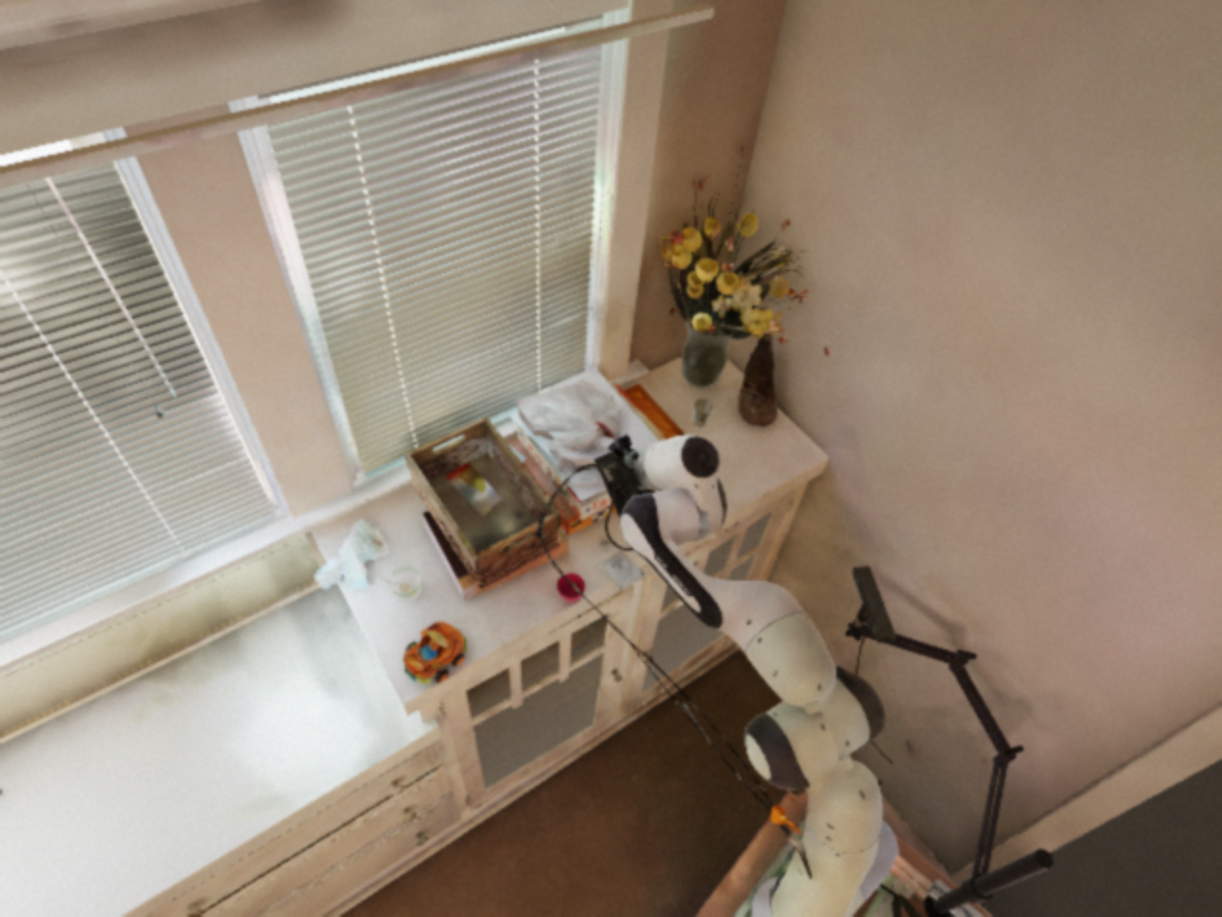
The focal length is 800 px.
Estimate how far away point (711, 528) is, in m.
1.344
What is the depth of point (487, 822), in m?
2.405
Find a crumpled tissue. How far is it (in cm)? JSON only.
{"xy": [350, 566], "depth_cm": 165.0}
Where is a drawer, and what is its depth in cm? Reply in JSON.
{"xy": [344, 843], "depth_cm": 186.2}
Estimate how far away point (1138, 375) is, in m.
1.244
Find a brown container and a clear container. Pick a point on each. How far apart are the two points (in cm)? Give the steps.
Brown container: pixel (482, 543), depth ≈ 165.7 cm
Clear container: pixel (394, 560), depth ≈ 161.9 cm
Difference across the image ≈ 17.3 cm
Depth difference = 165.7 − 161.9 = 3.8 cm
Total distance = √(difference across the image² + depth difference²) = √(17.3² + 3.8²) = 17.7 cm
